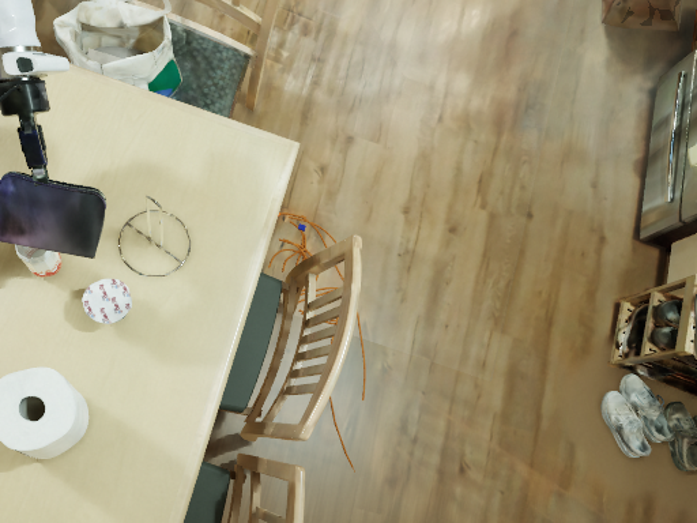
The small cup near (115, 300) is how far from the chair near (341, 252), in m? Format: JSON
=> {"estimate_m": 0.52}
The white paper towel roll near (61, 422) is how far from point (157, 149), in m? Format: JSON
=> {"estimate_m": 0.70}
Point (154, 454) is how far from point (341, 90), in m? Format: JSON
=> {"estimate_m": 1.62}
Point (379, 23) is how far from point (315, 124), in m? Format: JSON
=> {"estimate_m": 0.52}
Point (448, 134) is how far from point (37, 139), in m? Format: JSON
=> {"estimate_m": 1.86}
